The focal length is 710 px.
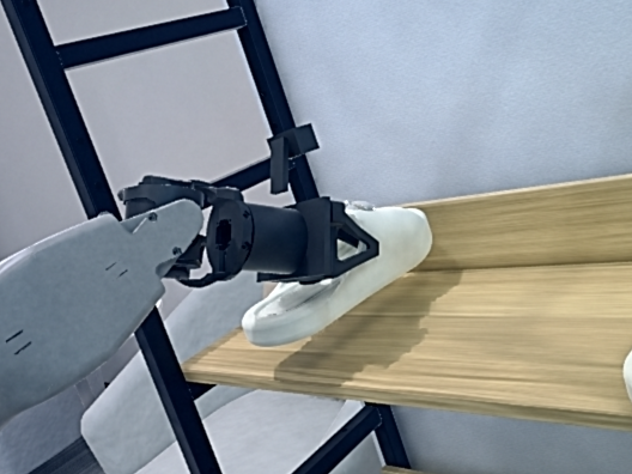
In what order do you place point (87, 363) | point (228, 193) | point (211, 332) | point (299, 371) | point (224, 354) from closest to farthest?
point (87, 363), point (228, 193), point (299, 371), point (224, 354), point (211, 332)

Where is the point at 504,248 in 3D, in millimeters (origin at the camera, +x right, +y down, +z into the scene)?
(195, 12, 737)

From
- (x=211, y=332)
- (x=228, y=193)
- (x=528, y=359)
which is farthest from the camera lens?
(x=211, y=332)

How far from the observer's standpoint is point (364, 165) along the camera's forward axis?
0.87 m

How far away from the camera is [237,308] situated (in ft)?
6.09

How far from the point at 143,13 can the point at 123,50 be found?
1.53 meters

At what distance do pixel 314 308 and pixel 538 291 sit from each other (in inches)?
8.25

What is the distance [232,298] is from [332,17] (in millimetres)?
1141

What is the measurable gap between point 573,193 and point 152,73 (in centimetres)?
181.2

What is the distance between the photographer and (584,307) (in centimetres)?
59.6

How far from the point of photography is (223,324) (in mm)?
1845

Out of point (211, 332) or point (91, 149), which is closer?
point (91, 149)

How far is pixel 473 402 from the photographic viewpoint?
515 mm

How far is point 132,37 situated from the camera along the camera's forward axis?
2.465ft

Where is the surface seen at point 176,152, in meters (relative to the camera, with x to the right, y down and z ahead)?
(-0.453, -0.275, 2.317)

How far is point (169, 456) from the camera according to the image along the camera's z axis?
1604mm

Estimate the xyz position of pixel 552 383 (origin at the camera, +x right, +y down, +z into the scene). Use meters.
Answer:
(0.164, 0.102, 0.499)

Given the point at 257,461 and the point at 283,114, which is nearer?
the point at 283,114

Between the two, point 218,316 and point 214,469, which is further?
point 218,316

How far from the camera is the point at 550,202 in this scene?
68.3cm

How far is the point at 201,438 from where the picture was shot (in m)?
0.78

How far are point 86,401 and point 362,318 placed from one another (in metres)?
1.62

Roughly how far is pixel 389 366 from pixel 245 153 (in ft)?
5.07
